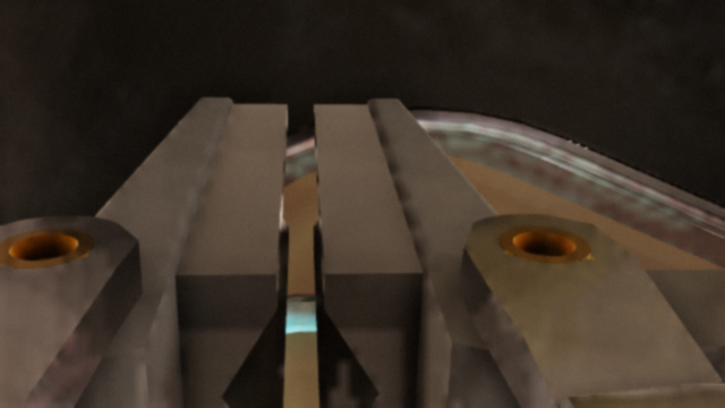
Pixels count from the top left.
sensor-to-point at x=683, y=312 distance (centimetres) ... 5
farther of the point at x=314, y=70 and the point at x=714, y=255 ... point at x=714, y=255
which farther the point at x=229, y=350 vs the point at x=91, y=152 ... point at x=91, y=152
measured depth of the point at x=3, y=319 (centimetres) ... 4
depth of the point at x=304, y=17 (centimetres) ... 14
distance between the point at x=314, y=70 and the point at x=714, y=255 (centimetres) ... 11
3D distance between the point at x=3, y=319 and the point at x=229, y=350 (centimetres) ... 2
